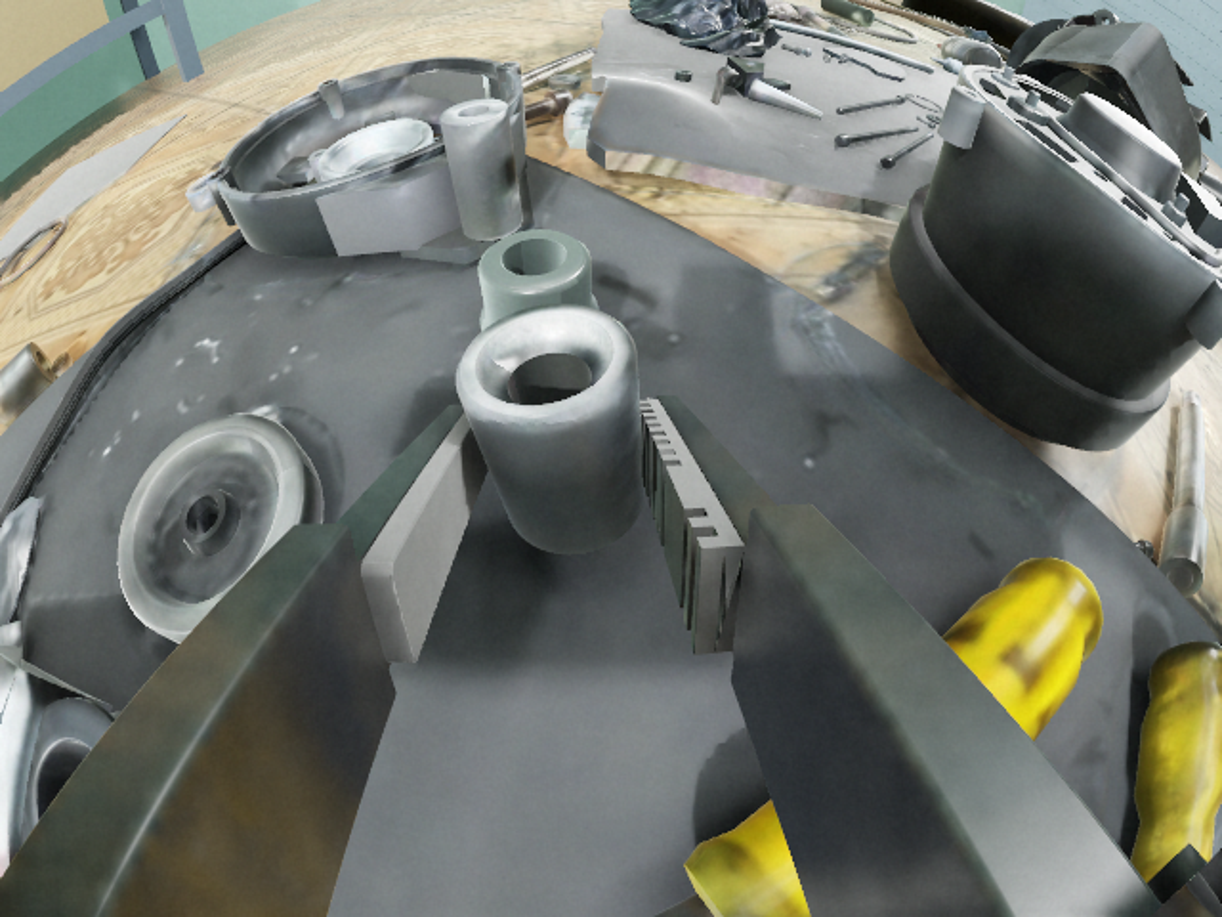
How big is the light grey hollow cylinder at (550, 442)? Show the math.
Real span ≈ 4.2 cm
Endpoints: (542, 305), (558, 553)
Span in pixels = √((558 - 542)² + (553 - 305)²) = 249 px
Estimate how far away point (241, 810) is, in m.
0.021
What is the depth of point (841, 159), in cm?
24.2
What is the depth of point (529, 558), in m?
0.118
